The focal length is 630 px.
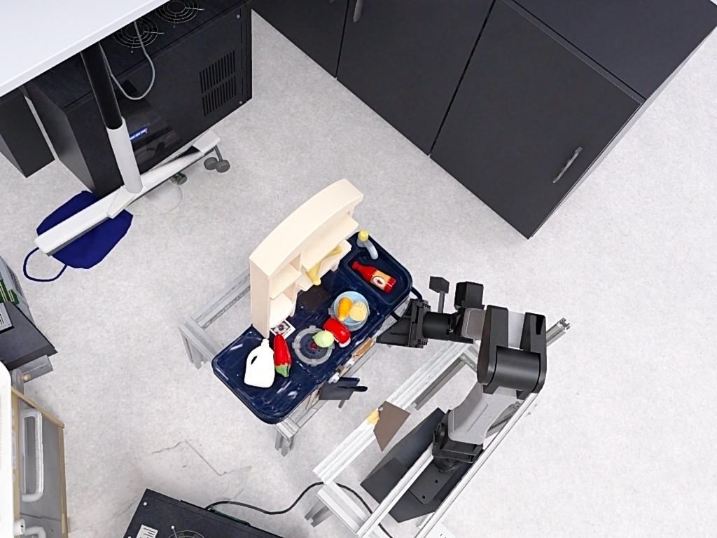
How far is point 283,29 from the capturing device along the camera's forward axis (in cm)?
223.8

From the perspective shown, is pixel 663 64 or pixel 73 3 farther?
pixel 663 64

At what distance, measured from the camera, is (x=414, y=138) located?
2116mm

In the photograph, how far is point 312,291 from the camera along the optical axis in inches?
52.99

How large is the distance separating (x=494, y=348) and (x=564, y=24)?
94.7 cm

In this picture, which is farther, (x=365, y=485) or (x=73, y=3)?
(x=365, y=485)

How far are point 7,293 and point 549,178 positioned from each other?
5.067ft

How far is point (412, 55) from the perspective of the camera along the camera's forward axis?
6.117 feet

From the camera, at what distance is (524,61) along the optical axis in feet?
5.243

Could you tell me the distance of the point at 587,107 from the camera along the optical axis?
1554 mm

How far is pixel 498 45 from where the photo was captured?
1.621 m

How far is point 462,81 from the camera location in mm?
1792

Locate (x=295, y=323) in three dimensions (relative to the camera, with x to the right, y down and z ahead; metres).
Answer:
(-0.130, 0.112, 1.310)

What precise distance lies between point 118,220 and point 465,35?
112.7 centimetres

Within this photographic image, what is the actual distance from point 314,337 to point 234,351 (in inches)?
6.37

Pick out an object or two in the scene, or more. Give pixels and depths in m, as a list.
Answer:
- dark blue oven door (339, 391): 1.397 m
- white bottle (263, 367): 1.228 m
- red sauce bottle (372, 275): 1.375 m

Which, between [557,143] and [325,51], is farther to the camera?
[325,51]

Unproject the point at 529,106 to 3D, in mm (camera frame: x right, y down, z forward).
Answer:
(454, -432, 1678)
